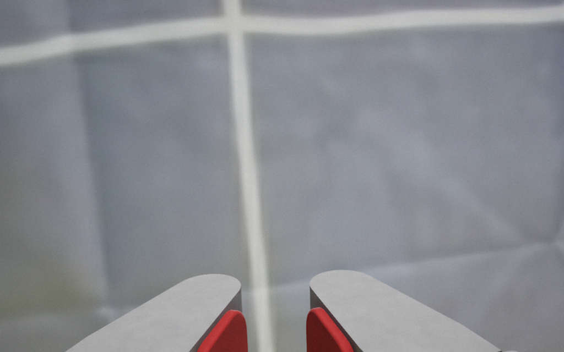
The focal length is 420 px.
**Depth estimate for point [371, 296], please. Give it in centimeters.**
11.1 centimeters

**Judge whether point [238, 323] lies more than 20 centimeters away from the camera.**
No

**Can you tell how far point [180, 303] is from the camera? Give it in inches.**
4.3 inches

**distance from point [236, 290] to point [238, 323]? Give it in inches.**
0.4 inches

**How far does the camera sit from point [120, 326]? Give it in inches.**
3.9 inches

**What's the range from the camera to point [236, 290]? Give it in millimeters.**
117 millimeters

